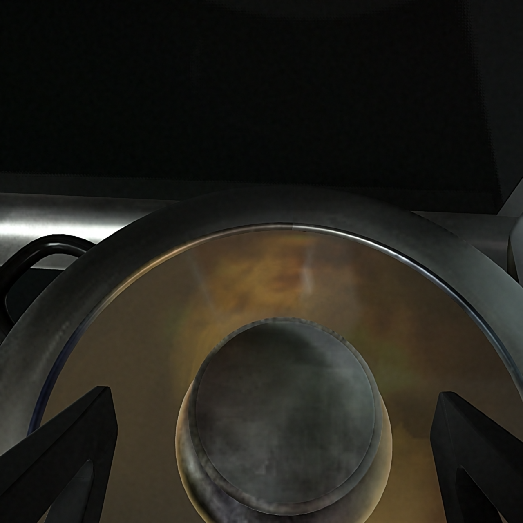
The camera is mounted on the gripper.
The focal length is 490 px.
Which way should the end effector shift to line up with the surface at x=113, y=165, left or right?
left
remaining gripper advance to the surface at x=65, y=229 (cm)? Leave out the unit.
31
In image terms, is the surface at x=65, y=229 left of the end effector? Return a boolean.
True
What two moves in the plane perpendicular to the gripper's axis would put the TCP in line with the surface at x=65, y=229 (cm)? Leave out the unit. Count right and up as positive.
(-18, -10)
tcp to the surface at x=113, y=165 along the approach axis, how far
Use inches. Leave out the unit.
11
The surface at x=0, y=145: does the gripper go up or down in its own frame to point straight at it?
down
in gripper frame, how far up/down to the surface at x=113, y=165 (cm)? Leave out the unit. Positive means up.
-4
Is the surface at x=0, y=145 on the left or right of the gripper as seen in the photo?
left
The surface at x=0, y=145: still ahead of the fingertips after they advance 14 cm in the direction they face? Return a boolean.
True
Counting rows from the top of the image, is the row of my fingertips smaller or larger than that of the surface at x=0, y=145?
Larger
